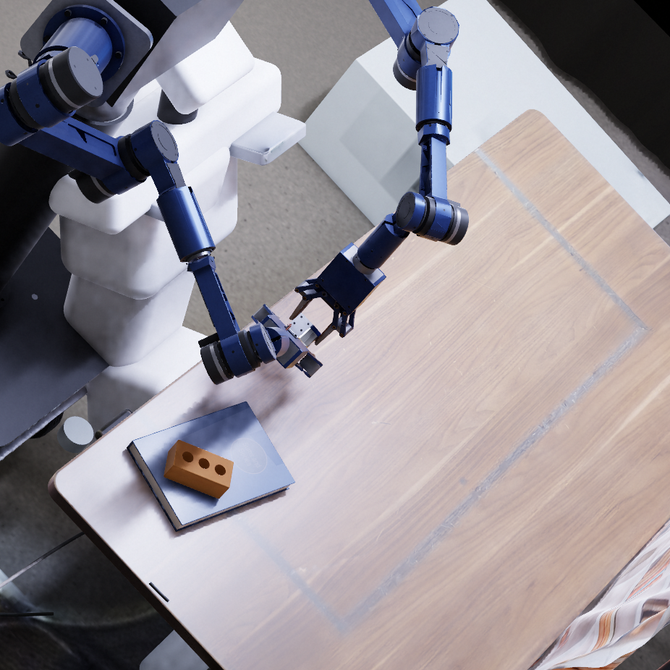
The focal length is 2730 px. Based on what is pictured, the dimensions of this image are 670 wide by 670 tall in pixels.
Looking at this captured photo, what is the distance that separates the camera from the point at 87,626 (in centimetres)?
521.3

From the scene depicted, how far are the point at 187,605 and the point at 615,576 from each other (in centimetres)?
89.2

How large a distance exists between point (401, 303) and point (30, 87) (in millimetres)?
1053

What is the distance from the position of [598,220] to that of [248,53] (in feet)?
2.774

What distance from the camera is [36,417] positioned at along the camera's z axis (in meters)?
4.920

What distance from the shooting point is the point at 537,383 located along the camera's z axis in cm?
488.7

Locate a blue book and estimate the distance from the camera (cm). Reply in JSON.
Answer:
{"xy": [255, 484], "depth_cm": 441.9}

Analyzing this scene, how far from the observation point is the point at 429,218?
434.7 centimetres

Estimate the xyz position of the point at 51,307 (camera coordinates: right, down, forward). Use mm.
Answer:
(-527, -52, 5074)

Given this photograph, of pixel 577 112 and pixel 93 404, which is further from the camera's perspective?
pixel 577 112

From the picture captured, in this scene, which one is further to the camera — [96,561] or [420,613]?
[96,561]

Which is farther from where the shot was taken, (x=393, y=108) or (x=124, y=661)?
(x=393, y=108)

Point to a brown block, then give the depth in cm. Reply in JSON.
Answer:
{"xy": [194, 464], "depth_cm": 433.0}

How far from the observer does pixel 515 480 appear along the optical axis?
4.734 metres

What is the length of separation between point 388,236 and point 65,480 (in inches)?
25.45

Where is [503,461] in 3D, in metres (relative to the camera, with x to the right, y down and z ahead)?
(0.293, 0.220, 4.744)

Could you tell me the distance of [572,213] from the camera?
16.971ft

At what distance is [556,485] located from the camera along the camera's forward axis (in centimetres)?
477.4

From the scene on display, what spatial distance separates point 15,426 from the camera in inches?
192.40
